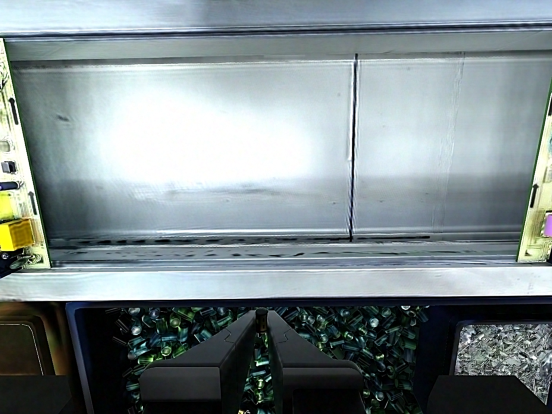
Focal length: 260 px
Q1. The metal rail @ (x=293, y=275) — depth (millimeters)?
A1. I'd estimate 181 mm.

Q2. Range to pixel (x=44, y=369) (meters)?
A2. The depth is 0.194 m.

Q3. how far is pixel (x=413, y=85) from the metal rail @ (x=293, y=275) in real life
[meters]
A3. Best guess: 0.178 m.

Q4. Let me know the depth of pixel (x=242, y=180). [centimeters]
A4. Around 22.9 cm.

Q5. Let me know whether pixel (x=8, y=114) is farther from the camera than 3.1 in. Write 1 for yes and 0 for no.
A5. 1

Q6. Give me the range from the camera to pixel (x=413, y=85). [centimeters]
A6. Looks like 21.2 cm.

